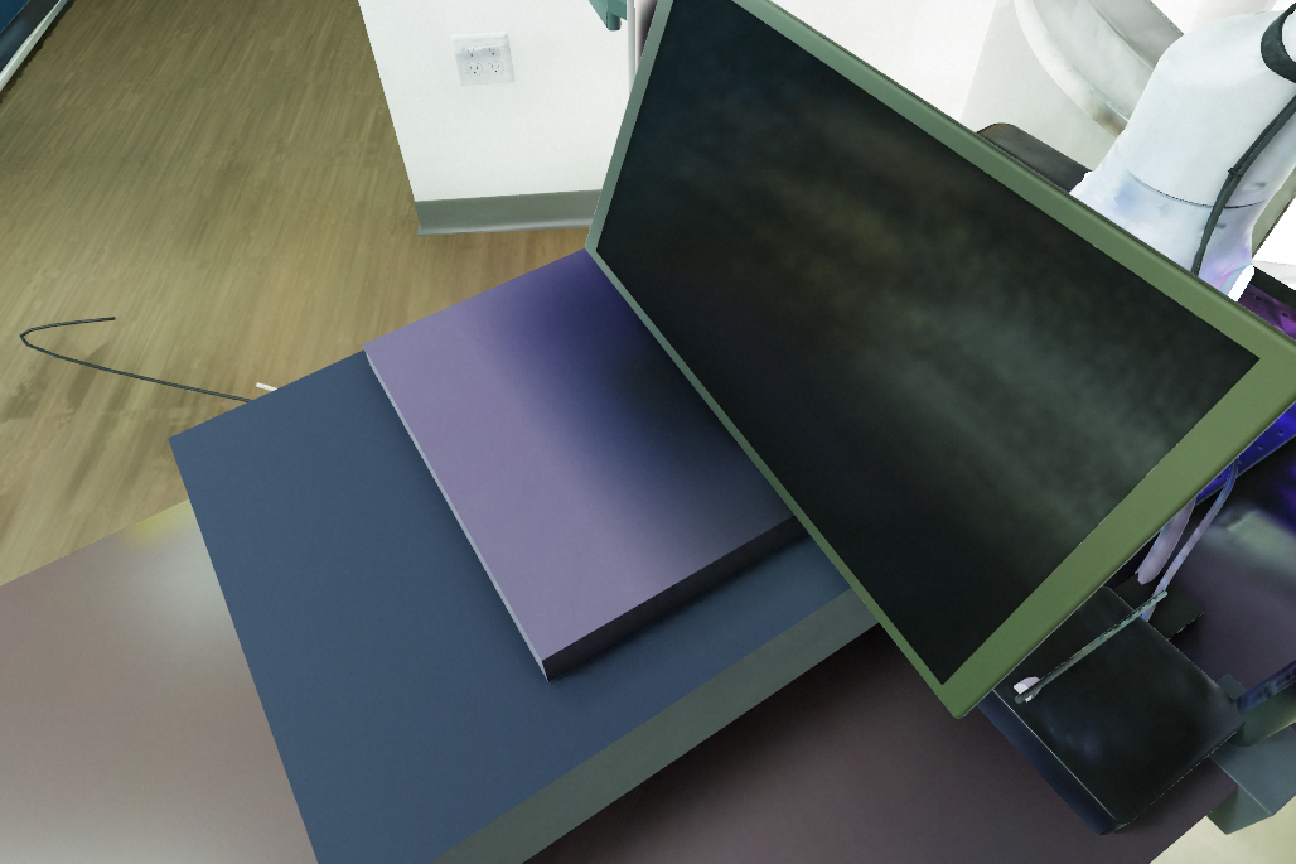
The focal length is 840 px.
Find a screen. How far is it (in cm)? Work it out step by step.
Location: (881, 265)
Endpoints: (626, 636), (1006, 152)
Apparent size = √((1006 - 626)² + (636 - 152)²) = 615 px
Real size ≈ 32.3 cm
Depth = focal length × real size / apparent size = 840 × 32.3 / 615 = 44.1 cm
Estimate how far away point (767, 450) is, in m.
0.529
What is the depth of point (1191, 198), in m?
0.601
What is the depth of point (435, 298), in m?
1.993
